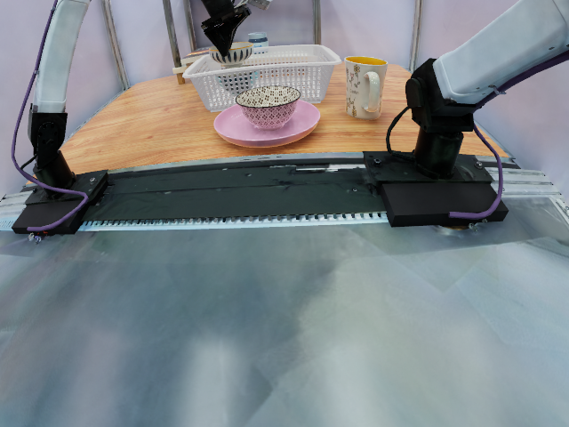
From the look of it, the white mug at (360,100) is 493 mm from the camera.
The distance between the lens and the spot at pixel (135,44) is 862 mm.
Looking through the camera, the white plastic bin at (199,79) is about 514 mm away.
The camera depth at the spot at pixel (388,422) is 156 mm.
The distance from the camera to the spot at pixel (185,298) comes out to 247 mm.
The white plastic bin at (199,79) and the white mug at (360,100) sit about 335 mm from each other.
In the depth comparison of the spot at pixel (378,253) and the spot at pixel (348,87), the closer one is the spot at pixel (378,253).
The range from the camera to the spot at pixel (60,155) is 339 mm.
